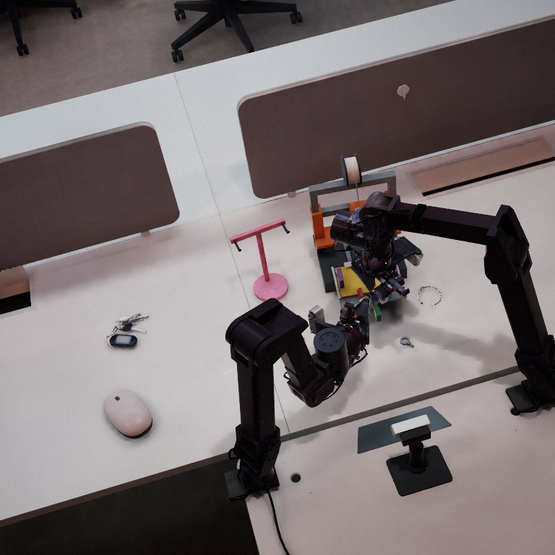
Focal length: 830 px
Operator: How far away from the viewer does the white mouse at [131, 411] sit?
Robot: The depth of the white mouse at [131, 411] is 1.74m.
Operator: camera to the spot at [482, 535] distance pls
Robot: Seen from the camera, the spot at [482, 535] lies at a depth of 1.51m.
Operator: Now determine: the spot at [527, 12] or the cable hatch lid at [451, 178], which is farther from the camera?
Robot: Of the pair the spot at [527, 12] and the cable hatch lid at [451, 178], the one farther out is the spot at [527, 12].
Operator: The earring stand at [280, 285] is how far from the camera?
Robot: Measured from the camera, the earring stand at [280, 285] is 1.97m away.
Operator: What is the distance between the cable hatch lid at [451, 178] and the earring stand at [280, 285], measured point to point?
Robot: Measured point to point, the cable hatch lid at [451, 178] and the earring stand at [280, 285] are 0.56m apart.
